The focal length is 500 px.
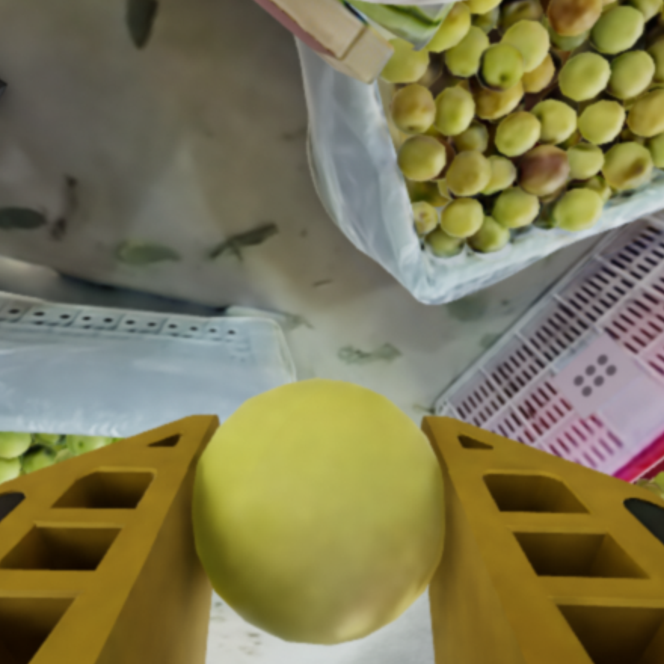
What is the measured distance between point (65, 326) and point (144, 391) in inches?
5.39

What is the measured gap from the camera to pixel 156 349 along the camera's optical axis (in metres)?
0.581

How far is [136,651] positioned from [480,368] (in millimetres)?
894

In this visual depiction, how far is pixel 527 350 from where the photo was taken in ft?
2.788

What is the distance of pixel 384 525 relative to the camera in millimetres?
65

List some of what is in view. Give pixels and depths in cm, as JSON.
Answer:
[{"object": "green plum", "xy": [353, 515], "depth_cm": 6.4}]

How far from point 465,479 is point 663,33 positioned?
515 mm

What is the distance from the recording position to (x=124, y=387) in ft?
1.754

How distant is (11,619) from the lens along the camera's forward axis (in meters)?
0.051

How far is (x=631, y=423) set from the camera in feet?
2.247

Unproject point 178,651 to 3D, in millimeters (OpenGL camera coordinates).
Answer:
(-20, -41, -67)

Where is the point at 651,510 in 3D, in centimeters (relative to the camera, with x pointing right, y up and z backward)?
(3.8, -2.1, -6.4)

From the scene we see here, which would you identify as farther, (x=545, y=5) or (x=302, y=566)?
(x=545, y=5)

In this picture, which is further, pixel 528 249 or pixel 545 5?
pixel 528 249

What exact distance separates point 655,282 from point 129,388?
0.716 meters

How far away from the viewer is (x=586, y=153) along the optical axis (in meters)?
0.460

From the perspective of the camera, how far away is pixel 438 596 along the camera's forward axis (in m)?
0.081

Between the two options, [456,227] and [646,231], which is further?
[646,231]
